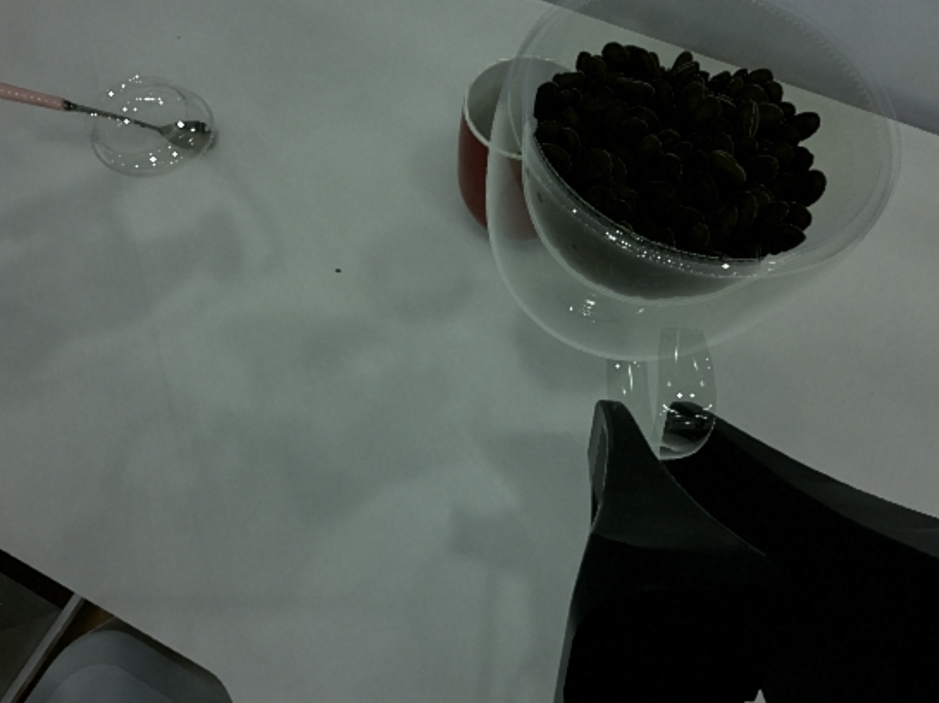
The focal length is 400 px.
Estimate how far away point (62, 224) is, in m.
0.302
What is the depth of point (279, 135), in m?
0.334
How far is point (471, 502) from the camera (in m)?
0.250
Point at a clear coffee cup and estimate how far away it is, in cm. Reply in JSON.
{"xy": [567, 278], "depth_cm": 9.2}
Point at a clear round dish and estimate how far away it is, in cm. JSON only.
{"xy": [131, 142], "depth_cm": 32.5}
